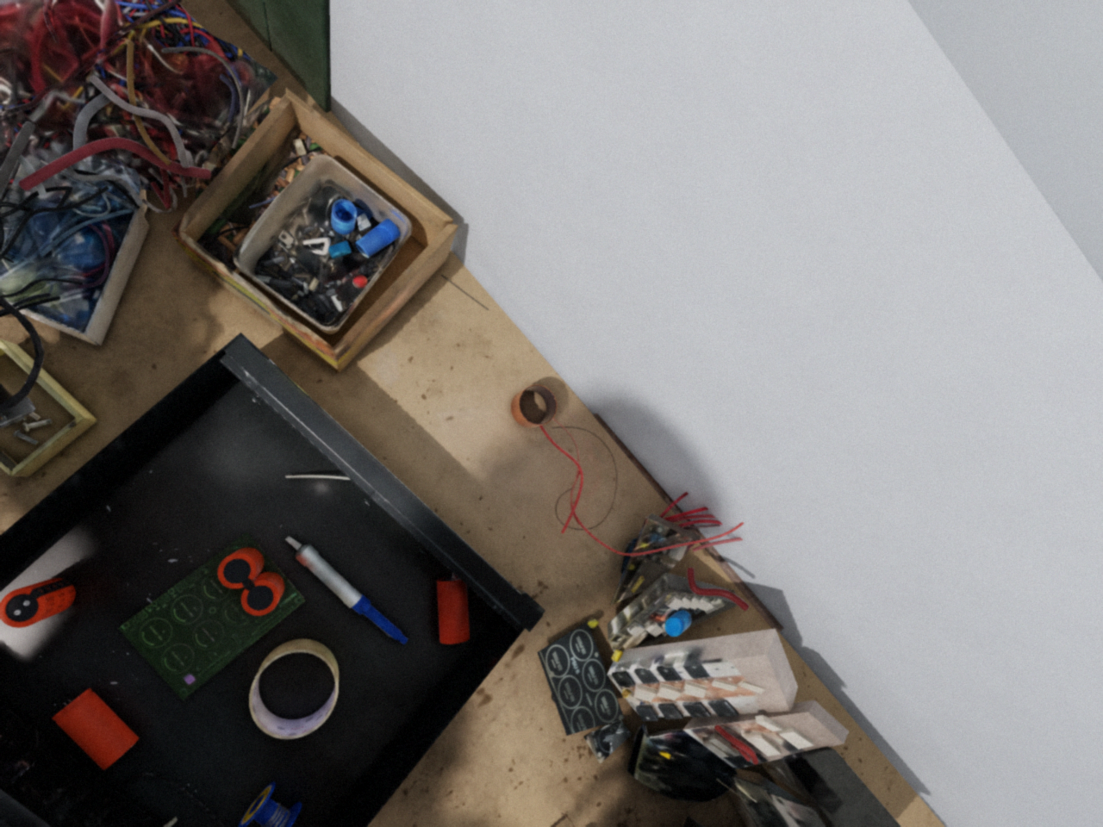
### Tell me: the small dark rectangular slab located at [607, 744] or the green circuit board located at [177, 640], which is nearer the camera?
green circuit board

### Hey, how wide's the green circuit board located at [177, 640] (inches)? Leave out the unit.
4.0

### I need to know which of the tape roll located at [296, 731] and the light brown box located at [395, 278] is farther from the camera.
light brown box

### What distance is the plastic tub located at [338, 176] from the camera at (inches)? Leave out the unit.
28.2

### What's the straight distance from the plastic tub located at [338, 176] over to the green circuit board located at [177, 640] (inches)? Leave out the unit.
21.3

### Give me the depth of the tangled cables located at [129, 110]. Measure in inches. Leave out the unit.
23.5

